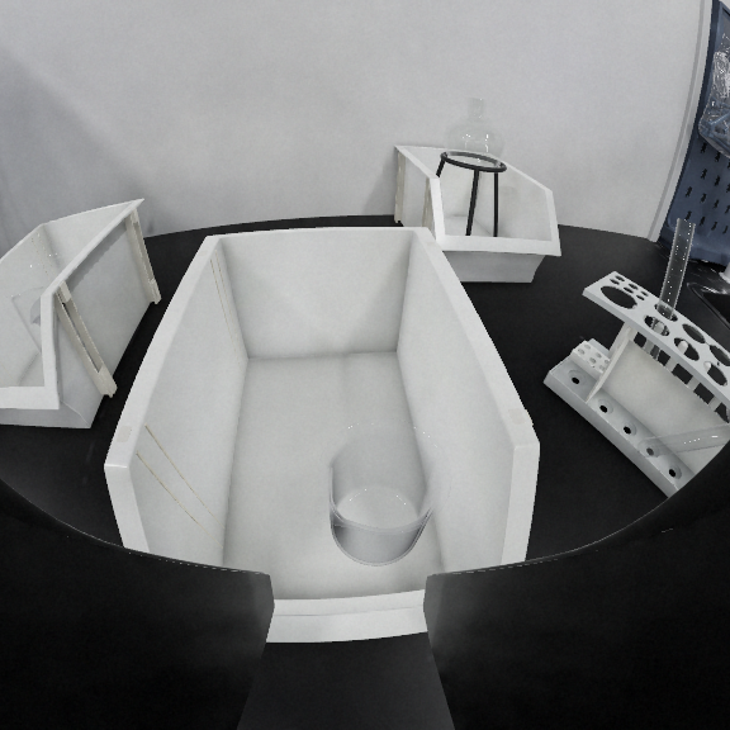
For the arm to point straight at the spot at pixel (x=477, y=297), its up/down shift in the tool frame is 7.8 cm up.
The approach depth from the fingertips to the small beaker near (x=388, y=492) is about 13.1 cm.
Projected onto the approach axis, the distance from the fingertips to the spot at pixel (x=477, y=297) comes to 31.6 cm.
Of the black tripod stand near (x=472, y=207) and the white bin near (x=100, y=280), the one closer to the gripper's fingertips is the white bin.
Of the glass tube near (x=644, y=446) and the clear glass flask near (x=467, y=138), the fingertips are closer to the glass tube.
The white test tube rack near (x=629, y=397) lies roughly 28.7 cm from the fingertips.
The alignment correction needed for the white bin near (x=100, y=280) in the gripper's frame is 21.6 cm to the left and 9.7 cm up.
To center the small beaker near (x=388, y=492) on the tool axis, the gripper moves 2.1 cm to the right and 4.3 cm down.
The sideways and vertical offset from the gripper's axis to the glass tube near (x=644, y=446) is 21.4 cm to the right and 2.6 cm down.
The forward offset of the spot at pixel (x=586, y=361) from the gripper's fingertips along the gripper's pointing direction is 21.1 cm.
